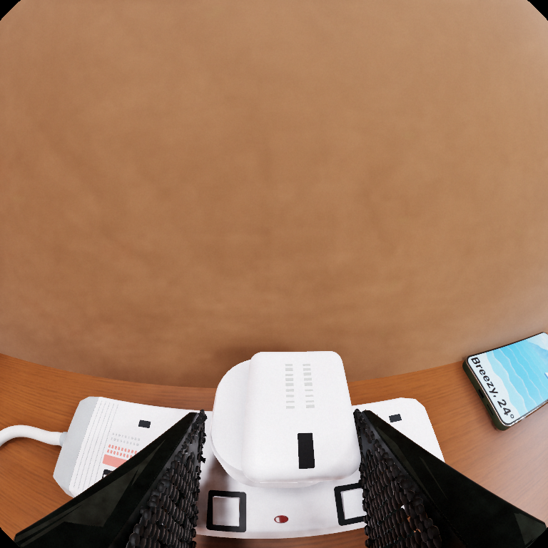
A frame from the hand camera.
**Question:** Distance from camera to the charger near (307, 402): does it exceed 36 millimetres? Format: JSON
**Answer:** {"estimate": true}

**Question:** From this vantage point, how far off is the spot at (430, 278), in millimetres? Format: JSON
**Answer:** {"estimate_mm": 115}

**Question:** Please compare the white power cord near (49, 438) and the phone near (500, 374) and say which is nearer to the camera. Format: JSON
**Answer:** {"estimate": "white power cord"}

**Question:** How far is the spot at (188, 465) from me, looking through this camera, in millimetres? Format: JSON
**Answer:** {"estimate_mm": 64}

